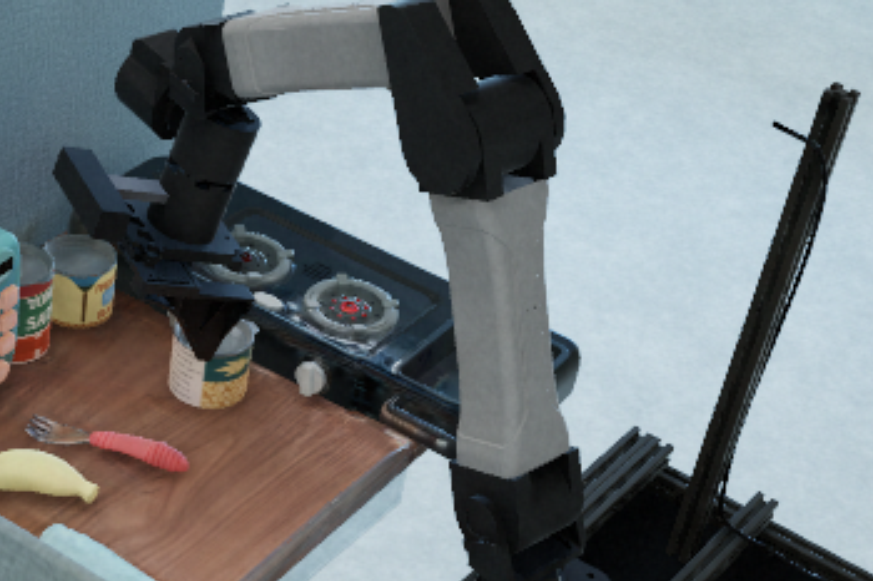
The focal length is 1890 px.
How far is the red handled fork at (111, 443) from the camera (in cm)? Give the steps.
True span: about 13.3 cm
Edges: (27, 425), (186, 460)
Apparent span = sqrt((186 - 27)^2 + (460 - 425)^2) = 163 px
Distance = focal length * true span / apparent span = 1890 * 13.3 / 163 = 154.2 cm
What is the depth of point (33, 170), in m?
1.68
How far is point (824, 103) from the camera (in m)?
1.30
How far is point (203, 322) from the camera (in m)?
1.50
